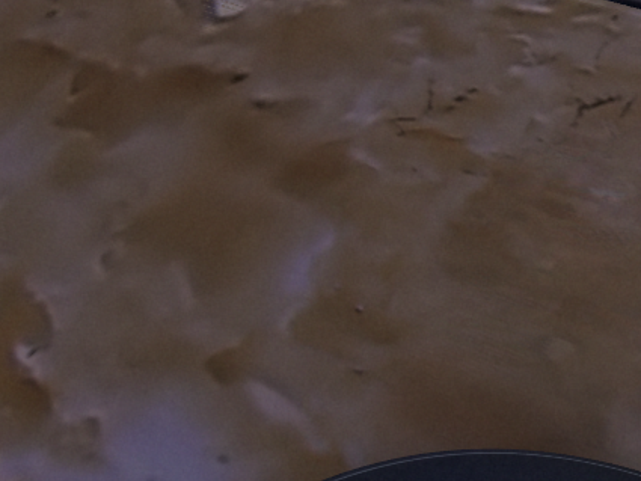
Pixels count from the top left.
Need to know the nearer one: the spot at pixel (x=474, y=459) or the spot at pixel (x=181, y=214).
I'd say the spot at pixel (x=474, y=459).
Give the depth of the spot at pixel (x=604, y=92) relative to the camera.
It's about 329mm away.
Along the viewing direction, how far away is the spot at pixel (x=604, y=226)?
It's roughly 279mm from the lens.
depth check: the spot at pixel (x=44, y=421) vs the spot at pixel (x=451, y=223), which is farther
The farther one is the spot at pixel (x=451, y=223).
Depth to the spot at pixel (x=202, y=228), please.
Roughly 280mm.
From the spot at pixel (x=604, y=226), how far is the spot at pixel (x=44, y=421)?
Close to 170mm.
